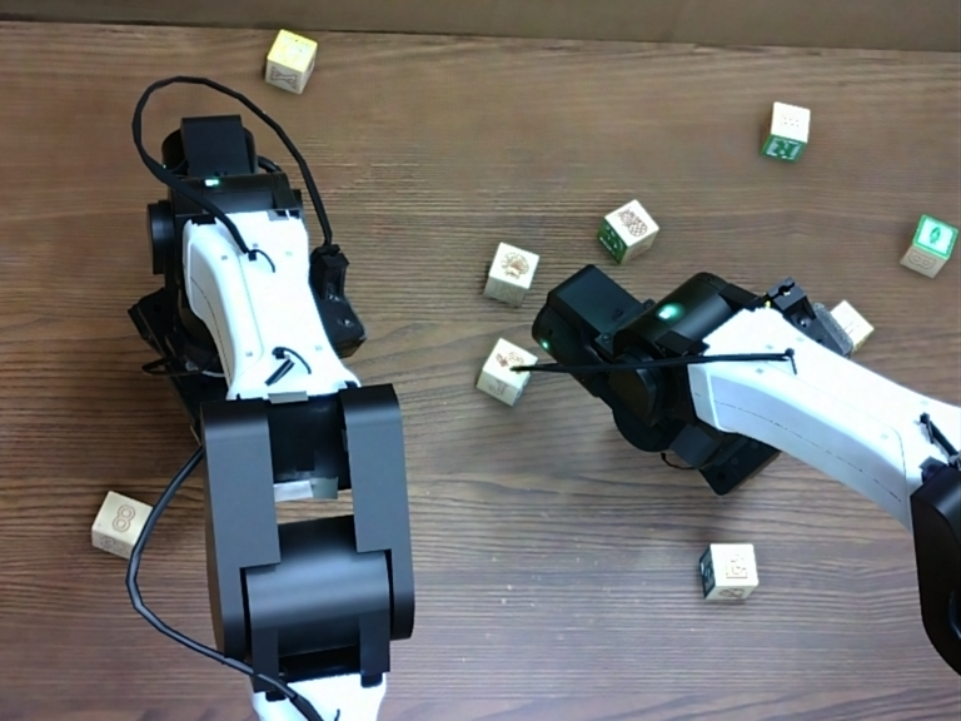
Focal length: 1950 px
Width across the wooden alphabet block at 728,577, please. From the image, the width of the wooden alphabet block at 728,577 is estimated at 4 cm.
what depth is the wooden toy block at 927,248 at The wooden toy block at 927,248 lies at roughly 147 cm from the camera.
